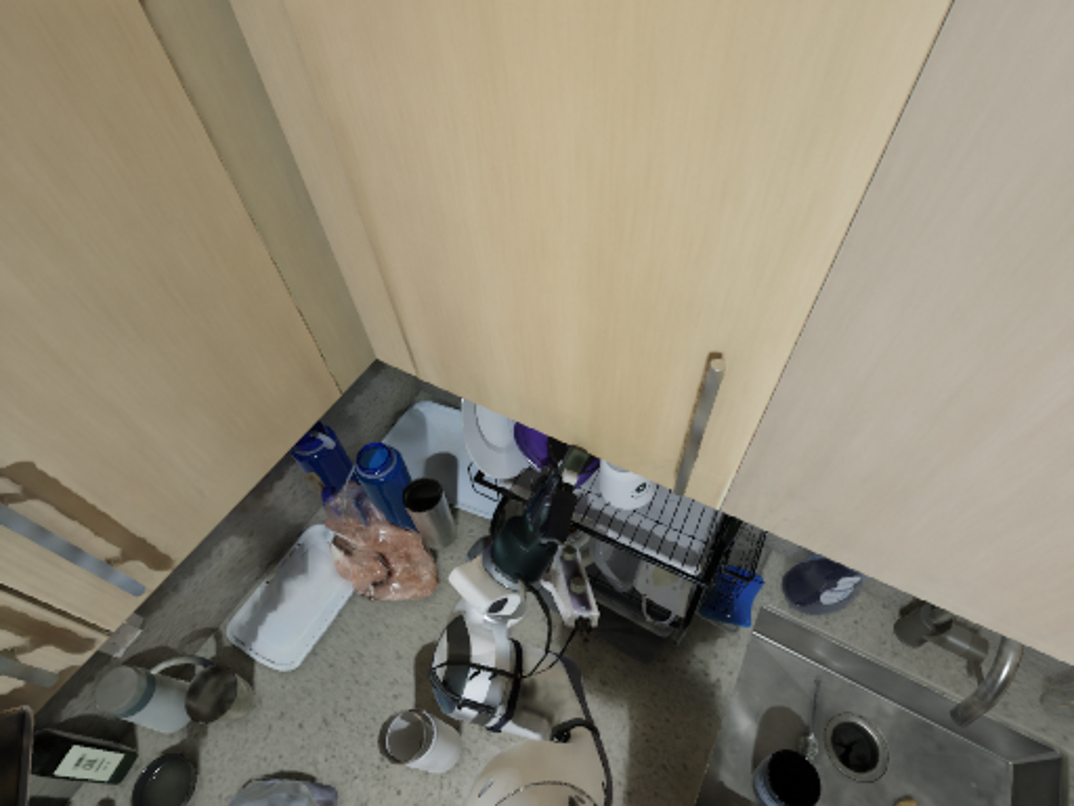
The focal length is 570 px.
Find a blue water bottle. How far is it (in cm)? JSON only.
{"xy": [384, 475], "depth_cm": 106.7}
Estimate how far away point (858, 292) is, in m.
0.36
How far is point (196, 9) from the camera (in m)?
0.43
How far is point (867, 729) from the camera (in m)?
1.14
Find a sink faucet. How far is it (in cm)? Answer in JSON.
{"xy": [982, 700], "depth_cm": 76.0}
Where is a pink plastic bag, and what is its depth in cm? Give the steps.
Location: (391, 574)
Edges: (325, 500), (422, 597)
Apparent span = sqrt((422 - 325)^2 + (597 - 500)^2) = 137 px
Physical span: about 27.6 cm
Distance from the camera = focal length * physical span / apparent span = 570 * 27.6 / 137 = 114.8 cm
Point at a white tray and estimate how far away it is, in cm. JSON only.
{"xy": [317, 597], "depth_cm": 117.4}
